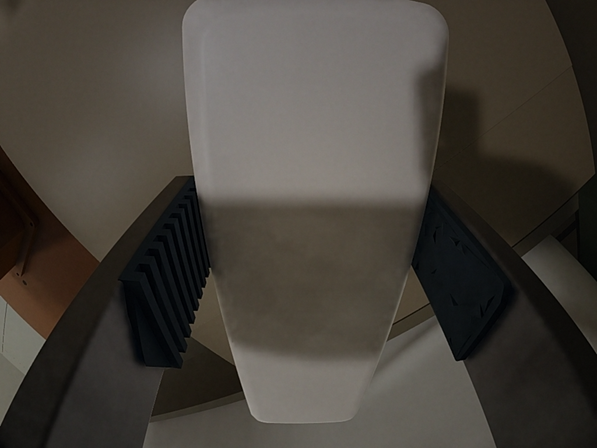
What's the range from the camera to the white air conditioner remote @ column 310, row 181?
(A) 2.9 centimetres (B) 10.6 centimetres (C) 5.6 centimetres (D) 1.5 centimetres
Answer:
C
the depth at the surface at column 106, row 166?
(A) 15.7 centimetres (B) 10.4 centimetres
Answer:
A
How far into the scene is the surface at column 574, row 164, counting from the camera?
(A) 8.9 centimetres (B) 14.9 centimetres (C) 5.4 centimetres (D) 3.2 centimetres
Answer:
B
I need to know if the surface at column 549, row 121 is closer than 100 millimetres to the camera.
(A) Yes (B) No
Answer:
B
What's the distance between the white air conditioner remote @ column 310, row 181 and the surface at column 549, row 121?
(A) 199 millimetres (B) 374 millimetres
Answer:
A
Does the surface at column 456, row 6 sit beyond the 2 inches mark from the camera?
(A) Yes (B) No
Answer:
A
